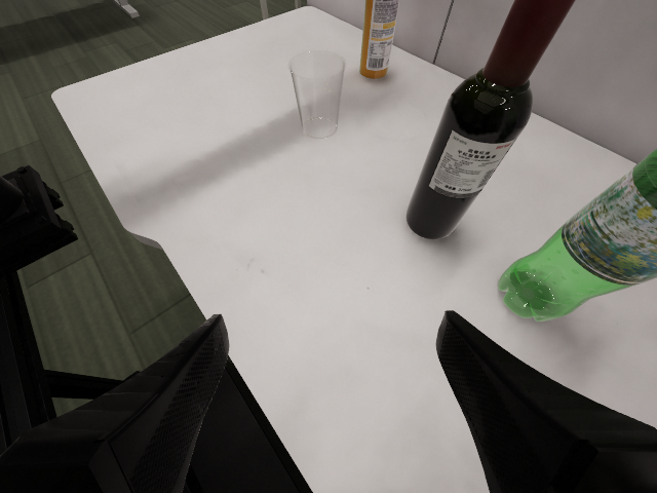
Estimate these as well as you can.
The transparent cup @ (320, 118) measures 0.062 meters across.
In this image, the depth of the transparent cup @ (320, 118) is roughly 0.382 meters.
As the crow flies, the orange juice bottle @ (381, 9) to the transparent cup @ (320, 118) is 0.206 meters.
